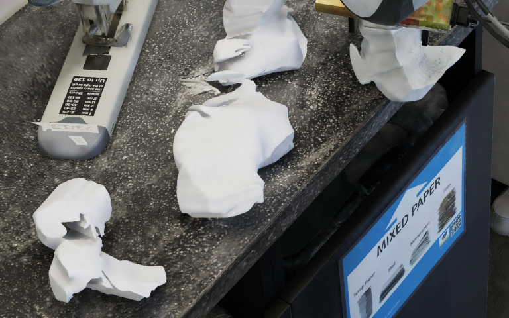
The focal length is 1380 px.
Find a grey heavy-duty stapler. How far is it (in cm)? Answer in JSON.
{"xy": [81, 112], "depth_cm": 156.3}
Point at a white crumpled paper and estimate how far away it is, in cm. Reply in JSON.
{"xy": [395, 63], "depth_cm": 149.3}
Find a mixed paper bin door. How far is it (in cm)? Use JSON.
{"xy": [380, 270], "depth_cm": 177.0}
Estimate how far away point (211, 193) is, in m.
1.40
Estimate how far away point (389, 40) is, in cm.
149.5
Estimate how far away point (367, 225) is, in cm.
169.1
